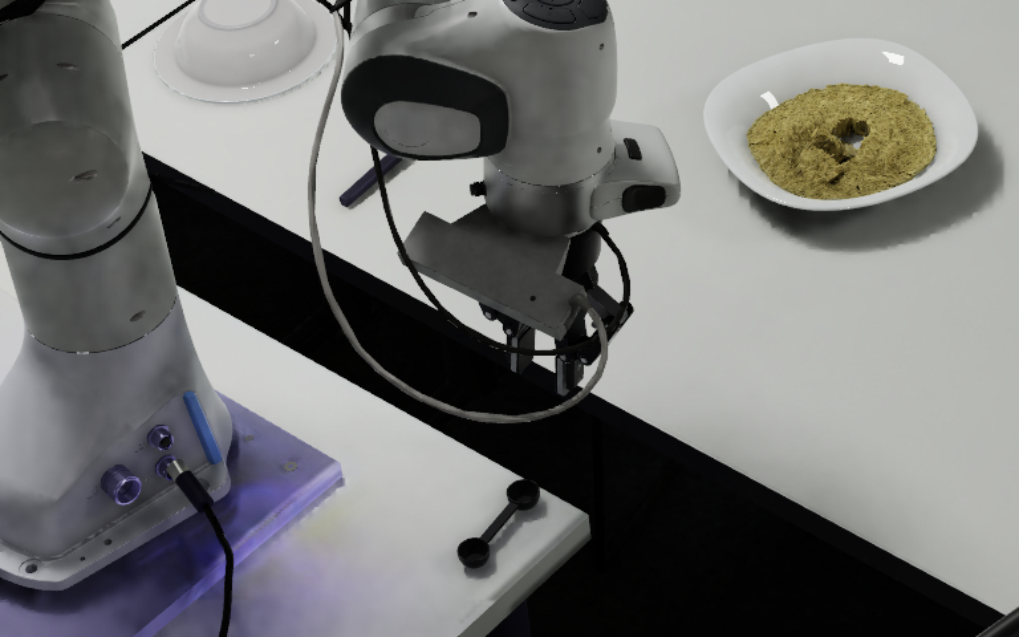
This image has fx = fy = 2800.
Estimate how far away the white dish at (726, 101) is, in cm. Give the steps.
True size ~ 21.1 cm
Opposite edges: (722, 158), (961, 90)
Size in pixels = sqrt((961 - 722)**2 + (158 - 90)**2) = 248 px
Distance = focal length * true size / size in pixels = 2800 * 21.1 / 248 = 238.2 cm
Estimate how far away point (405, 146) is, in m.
1.819
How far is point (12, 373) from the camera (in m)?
2.000
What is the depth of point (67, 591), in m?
1.993
